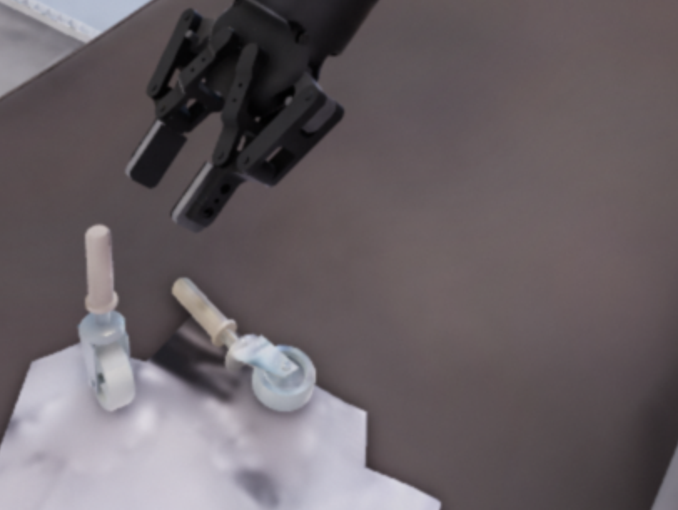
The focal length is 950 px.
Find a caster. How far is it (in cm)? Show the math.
Position in the image: (293, 373)
Edge pixels: (180, 279), (307, 401)
Apparent size = sqrt((307 - 180)^2 + (401 - 279)^2) = 176 px
True size: about 11.5 cm
Distance from the camera = focal length * true size / apparent size = 950 * 11.5 / 176 = 62.1 cm
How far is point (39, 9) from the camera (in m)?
1.349
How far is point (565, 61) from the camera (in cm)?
86.7
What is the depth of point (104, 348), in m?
0.562
